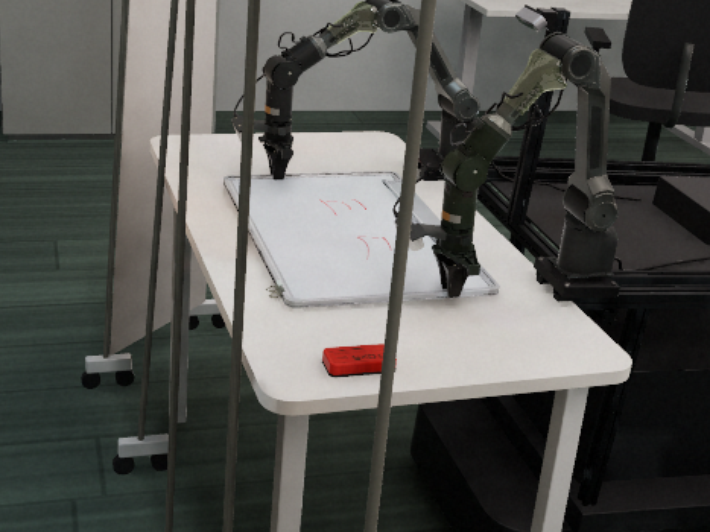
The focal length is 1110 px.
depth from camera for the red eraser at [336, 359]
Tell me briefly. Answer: About 1.69 meters.
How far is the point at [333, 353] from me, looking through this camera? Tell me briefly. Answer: That's 1.71 meters.
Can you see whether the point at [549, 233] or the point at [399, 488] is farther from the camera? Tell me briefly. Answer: Probably the point at [399, 488].
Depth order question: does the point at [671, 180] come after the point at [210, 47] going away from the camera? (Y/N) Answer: N
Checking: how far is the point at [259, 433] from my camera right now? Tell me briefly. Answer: I'd say 2.87 meters.
